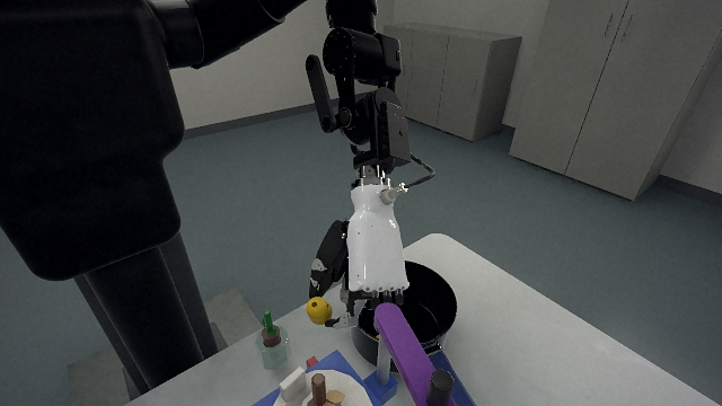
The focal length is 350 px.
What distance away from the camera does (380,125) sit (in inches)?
16.86

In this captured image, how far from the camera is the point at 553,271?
1.799 meters

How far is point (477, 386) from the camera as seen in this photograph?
52.1 centimetres

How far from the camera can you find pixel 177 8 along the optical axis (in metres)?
0.509

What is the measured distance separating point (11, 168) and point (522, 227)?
2.191 m

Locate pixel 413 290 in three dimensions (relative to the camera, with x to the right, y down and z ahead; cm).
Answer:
(9.6, 15.9, 64.6)

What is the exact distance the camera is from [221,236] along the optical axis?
199.2 centimetres

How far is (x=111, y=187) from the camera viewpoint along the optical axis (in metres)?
0.520

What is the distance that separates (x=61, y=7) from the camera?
39.9 centimetres

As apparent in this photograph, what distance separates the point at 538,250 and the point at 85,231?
1980mm

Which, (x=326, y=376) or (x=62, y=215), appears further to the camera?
(x=62, y=215)

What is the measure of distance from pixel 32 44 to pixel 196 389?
0.477 metres

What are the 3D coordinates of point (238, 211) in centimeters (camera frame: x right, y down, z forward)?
(-76.0, 5.3, 220.2)

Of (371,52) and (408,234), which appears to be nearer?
(371,52)

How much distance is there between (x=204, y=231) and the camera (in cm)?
202.4

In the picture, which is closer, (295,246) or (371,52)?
(371,52)

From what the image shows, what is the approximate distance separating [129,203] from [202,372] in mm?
280
